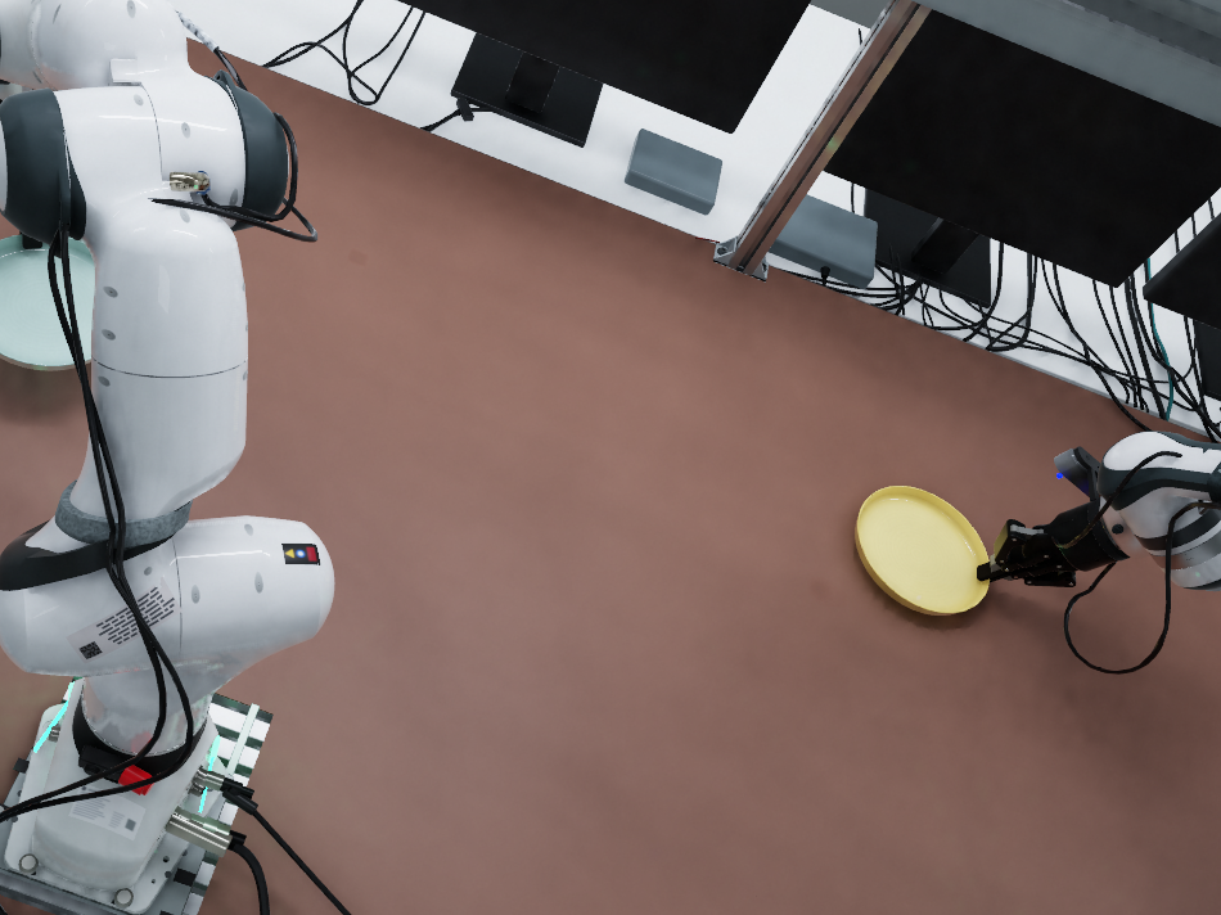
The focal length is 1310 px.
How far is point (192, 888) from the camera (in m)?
1.23
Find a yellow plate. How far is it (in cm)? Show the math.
Position in the image: (935, 551)
Opposite edges: (867, 498), (975, 605)
Size in the image = √((975 − 867)² + (605 − 498)²) = 152 px
Actual size ≈ 18.4 cm
Depth = focal length × actual size ÷ size in the image = 1310 × 18.4 ÷ 152 = 158.6 cm
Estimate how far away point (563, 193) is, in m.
1.91
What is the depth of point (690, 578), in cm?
156.9
